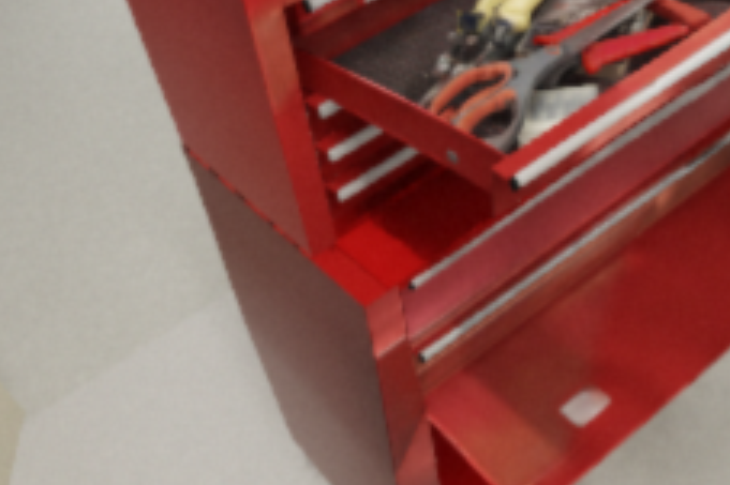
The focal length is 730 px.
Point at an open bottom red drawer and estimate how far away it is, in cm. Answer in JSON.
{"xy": [580, 399], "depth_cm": 73.0}
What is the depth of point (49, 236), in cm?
201.3
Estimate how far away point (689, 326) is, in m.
0.762
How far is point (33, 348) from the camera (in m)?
1.720
